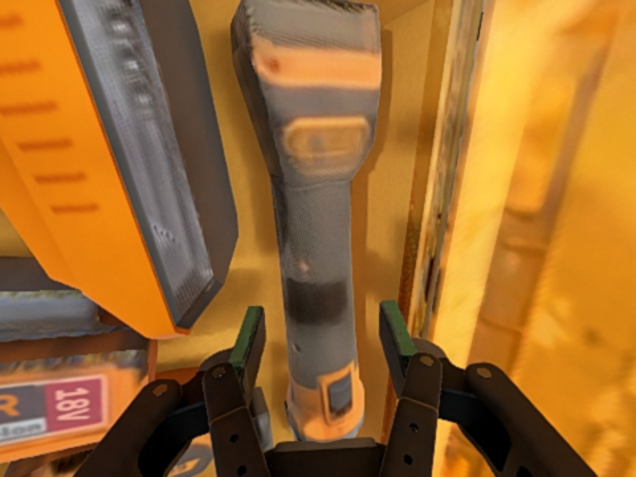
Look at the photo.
How far must the fingertips go to be at the spot at pixel (x=490, y=146) in cm?
=> about 13.3 centimeters
from the fingertips, is the spot at pixel (x=566, y=44) under 39 centimeters away
(Y/N)
=> Y
